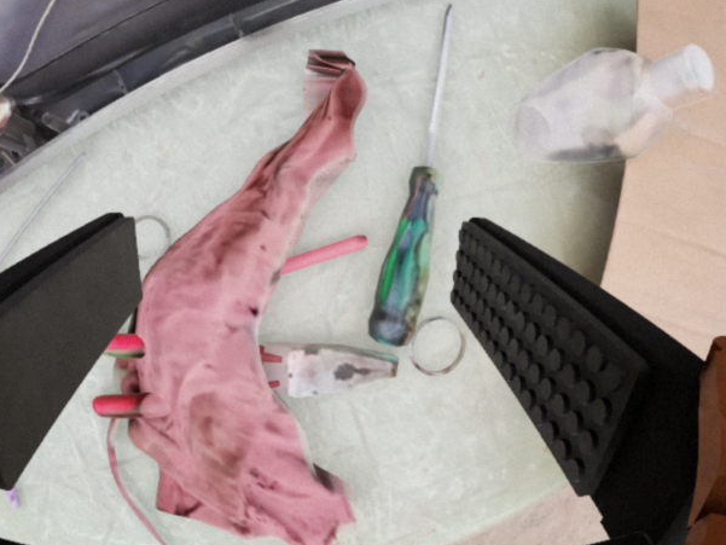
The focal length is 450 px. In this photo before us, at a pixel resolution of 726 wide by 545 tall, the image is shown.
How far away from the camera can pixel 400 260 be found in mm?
283

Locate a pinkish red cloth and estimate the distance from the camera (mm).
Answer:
(267, 474), 273 mm

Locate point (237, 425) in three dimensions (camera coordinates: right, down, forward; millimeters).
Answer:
(-78, 97, 268)

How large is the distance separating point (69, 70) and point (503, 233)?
243 millimetres

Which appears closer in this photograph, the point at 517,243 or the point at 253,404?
the point at 517,243

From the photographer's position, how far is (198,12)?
225 mm

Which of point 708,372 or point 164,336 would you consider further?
point 164,336

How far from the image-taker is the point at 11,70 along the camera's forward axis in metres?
0.168

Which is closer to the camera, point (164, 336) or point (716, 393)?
point (716, 393)

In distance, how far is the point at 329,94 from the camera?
0.813 ft

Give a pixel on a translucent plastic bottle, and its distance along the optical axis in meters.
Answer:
[578, 115], 0.234 meters

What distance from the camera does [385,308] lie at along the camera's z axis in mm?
283

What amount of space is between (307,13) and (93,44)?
12.7 cm

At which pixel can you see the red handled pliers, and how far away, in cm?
[282, 372], 28.2 cm

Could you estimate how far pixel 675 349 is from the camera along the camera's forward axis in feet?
0.149

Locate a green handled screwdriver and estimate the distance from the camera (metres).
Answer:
(406, 297), 0.281 metres

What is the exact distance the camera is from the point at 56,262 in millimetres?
60

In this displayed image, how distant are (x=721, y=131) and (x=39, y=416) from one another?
36.2 cm

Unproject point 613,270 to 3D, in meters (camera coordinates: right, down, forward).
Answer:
(0.160, -0.004, 0.261)

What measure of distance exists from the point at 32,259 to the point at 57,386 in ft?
0.070

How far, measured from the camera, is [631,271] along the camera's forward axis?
255 millimetres
